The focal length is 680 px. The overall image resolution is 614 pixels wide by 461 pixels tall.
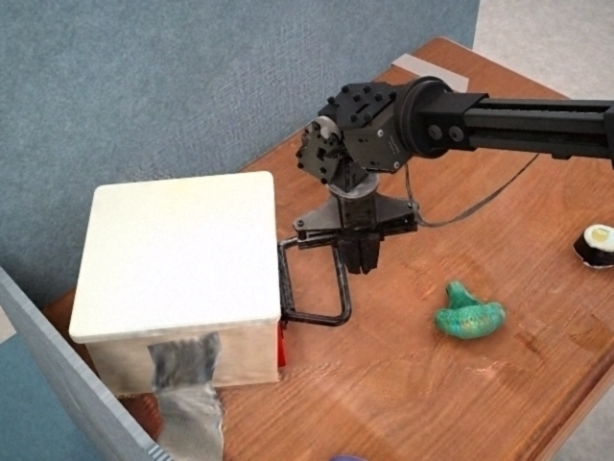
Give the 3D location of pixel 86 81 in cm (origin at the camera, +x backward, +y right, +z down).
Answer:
(-53.2, -17.2, -11.6)

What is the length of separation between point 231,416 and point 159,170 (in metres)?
0.241

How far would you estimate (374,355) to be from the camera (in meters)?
0.570

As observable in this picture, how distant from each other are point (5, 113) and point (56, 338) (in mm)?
171

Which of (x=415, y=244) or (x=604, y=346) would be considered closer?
(x=604, y=346)

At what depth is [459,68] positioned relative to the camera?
2.677ft

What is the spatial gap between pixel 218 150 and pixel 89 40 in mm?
198

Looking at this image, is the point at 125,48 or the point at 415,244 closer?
the point at 125,48

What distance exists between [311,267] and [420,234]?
0.363 ft

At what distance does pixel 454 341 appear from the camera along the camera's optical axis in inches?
22.65

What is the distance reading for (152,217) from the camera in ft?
1.794

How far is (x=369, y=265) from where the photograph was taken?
0.568m

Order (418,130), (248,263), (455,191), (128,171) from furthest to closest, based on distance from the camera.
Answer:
(455,191) → (128,171) → (248,263) → (418,130)

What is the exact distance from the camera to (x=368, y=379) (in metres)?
0.556

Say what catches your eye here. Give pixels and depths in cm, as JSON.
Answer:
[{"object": "drawer cabinet", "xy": [156, 282], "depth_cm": 50.4}, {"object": "green toy broccoli", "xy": [470, 316], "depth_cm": 55.9}]

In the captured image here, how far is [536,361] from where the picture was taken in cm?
55.9

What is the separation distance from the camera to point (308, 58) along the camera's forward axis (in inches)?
28.01

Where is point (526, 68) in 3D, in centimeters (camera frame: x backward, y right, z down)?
(-187.3, 60.2, -44.4)
